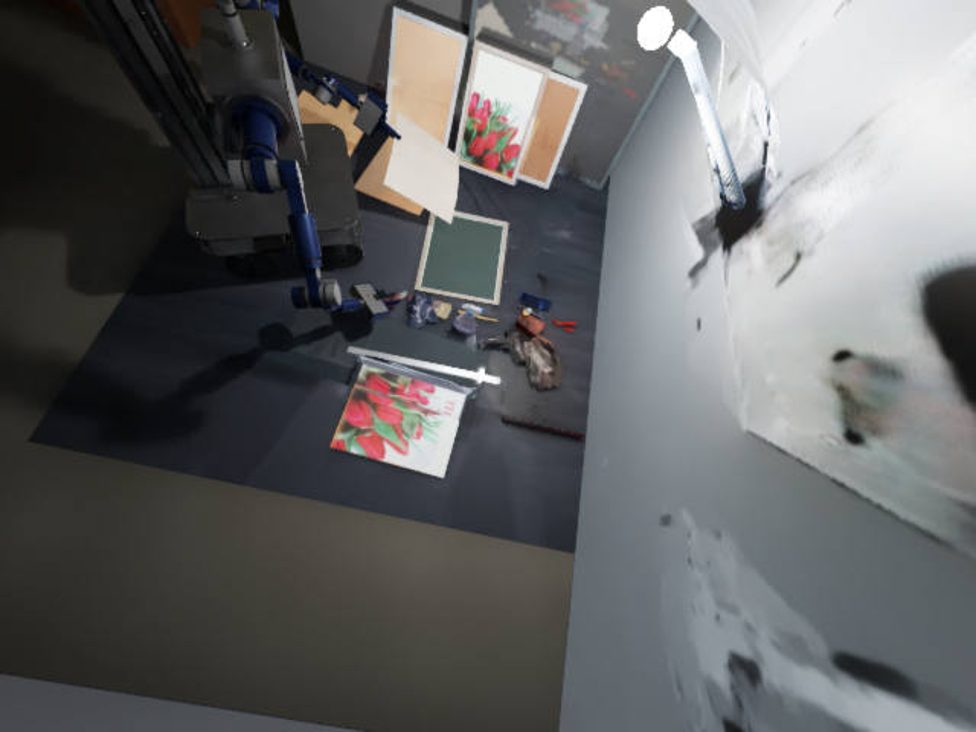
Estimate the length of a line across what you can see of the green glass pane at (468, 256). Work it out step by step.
Physical size ≈ 33.6 cm
Endpoints: (428, 249), (498, 262)
Size in pixels = √((498 − 428)² + (262 − 249)²) = 71 px
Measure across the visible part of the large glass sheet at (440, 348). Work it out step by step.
Physical size ≈ 50.4 cm
Endpoints: (370, 333), (487, 358)
Size in pixels = √((487 − 370)² + (358 − 333)²) = 120 px
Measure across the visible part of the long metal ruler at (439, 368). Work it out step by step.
Physical size ≈ 64.0 cm
Endpoints: (347, 349), (500, 381)
Size in pixels = √((500 − 347)² + (381 − 349)²) = 156 px
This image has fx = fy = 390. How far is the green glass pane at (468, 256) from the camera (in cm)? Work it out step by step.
Distance from the camera = focal length × physical size ÷ size in pixels = 390 × 33.6 ÷ 71 = 184.6 cm
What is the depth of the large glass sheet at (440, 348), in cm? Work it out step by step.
Distance from the camera = focal length × physical size ÷ size in pixels = 390 × 50.4 ÷ 120 = 163.8 cm
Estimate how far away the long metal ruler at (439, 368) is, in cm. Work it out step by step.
Distance from the camera = focal length × physical size ÷ size in pixels = 390 × 64.0 ÷ 156 = 160.0 cm
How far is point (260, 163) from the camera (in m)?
0.953
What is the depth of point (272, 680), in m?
1.179
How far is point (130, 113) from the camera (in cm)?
182.3
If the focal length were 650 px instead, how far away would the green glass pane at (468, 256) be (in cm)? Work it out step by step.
Distance from the camera = focal length × physical size ÷ size in pixels = 650 × 33.6 ÷ 71 = 307.6 cm
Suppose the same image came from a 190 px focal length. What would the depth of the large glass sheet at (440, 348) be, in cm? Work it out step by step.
Distance from the camera = focal length × physical size ÷ size in pixels = 190 × 50.4 ÷ 120 = 79.8 cm
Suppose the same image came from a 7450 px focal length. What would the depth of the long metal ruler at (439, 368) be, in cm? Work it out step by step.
Distance from the camera = focal length × physical size ÷ size in pixels = 7450 × 64.0 ÷ 156 = 3056.4 cm
